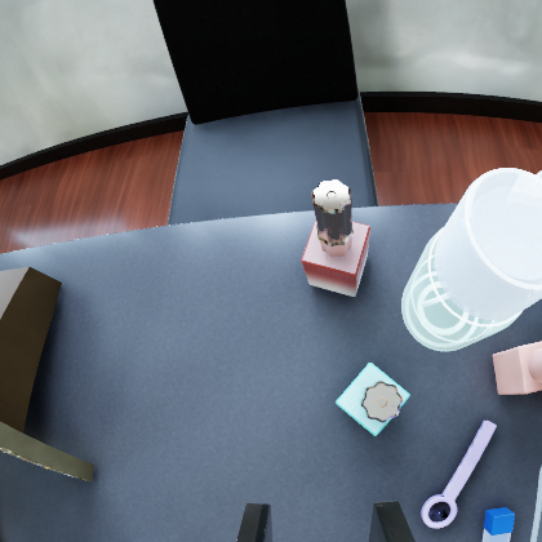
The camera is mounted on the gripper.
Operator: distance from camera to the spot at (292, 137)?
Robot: 62.7 centimetres
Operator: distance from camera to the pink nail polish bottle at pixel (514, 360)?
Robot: 14.9 centimetres
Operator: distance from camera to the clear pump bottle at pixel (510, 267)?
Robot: 8.5 centimetres
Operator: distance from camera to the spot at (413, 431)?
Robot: 17.6 centimetres
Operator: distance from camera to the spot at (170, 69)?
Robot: 105.1 centimetres
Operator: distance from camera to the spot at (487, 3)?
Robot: 66.8 centimetres
